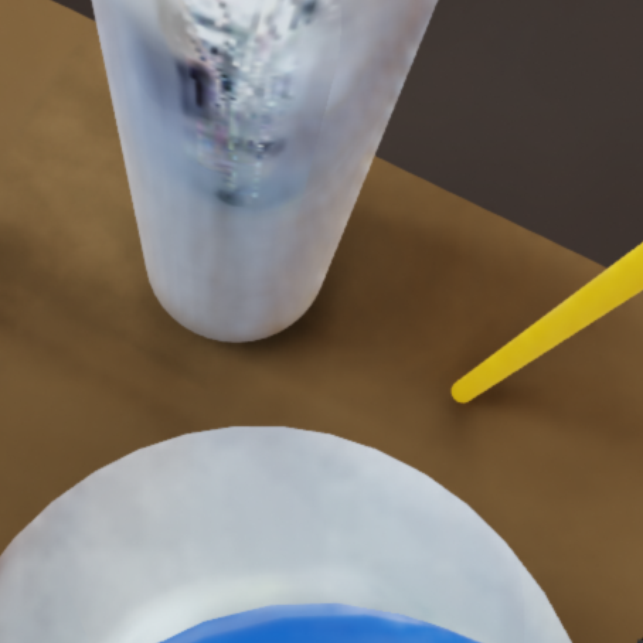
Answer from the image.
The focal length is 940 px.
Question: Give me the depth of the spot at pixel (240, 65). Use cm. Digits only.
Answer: 11.1

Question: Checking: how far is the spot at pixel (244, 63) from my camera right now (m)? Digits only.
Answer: 0.110

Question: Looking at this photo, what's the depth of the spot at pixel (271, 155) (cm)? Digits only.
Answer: 13.5

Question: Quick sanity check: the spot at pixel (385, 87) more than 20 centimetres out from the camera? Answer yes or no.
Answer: no

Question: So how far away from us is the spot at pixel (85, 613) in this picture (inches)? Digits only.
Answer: 2.0

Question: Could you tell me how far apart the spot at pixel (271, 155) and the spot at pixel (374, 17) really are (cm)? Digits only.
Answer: 3.2

